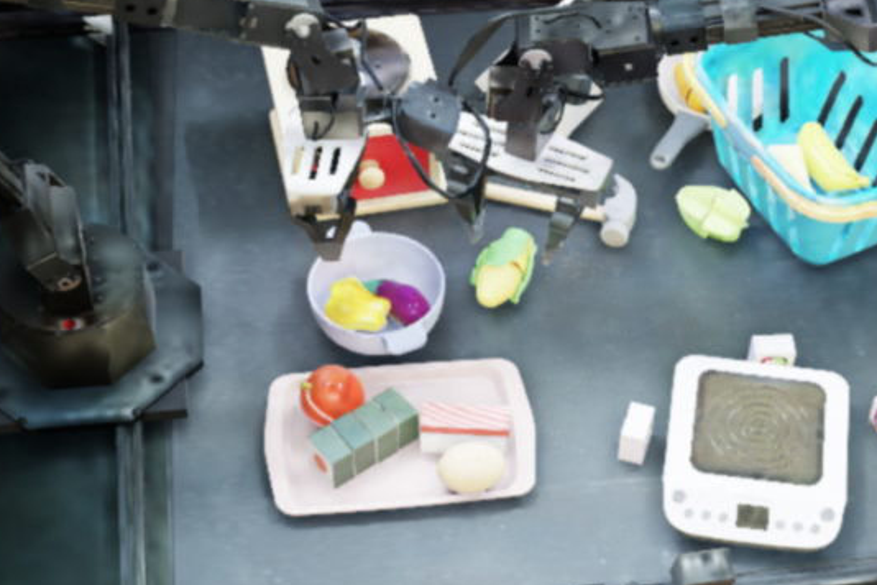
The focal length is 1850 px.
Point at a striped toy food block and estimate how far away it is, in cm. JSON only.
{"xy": [463, 421], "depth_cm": 157.3}
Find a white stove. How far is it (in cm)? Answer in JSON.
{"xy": [772, 432], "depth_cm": 159.7}
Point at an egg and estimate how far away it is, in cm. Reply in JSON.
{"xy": [470, 469], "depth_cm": 153.6}
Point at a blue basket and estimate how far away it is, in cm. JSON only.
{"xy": [812, 244], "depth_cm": 172.5}
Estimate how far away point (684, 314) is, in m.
1.72
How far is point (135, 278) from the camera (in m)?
1.56
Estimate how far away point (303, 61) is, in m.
1.41
